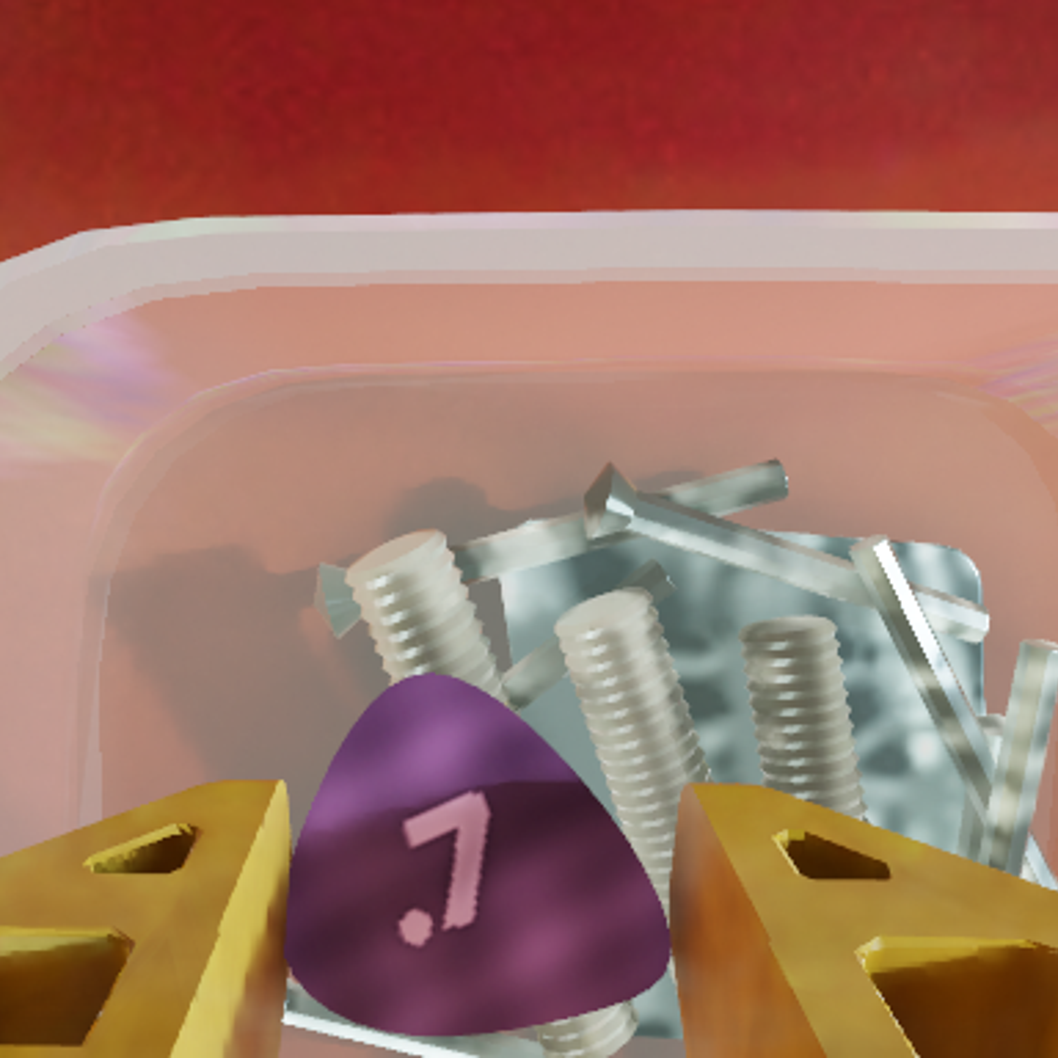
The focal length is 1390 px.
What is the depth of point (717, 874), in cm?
8.2
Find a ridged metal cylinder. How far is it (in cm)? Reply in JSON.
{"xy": [778, 659], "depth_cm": 12.1}
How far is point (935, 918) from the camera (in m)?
0.072
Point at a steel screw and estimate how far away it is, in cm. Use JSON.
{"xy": [869, 552], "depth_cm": 12.0}
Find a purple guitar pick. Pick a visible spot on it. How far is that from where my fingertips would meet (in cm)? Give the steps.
Where the fingertips would meet: at (475, 836), depth ≈ 9.5 cm
Purple guitar pick: at (414, 855), depth ≈ 9.6 cm
Ahead = object depth − fingertip depth = 9.6 − 9.5 = 0.1 cm
Right of the fingertips ≈ -0.4 cm
Down from the fingertips ≈ 0.2 cm
Straight-line distance = √(ahead² + right² + down²) = √(0.1² + (-0.4)² + 0.2²) = 0.5 cm
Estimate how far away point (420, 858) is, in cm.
9.6
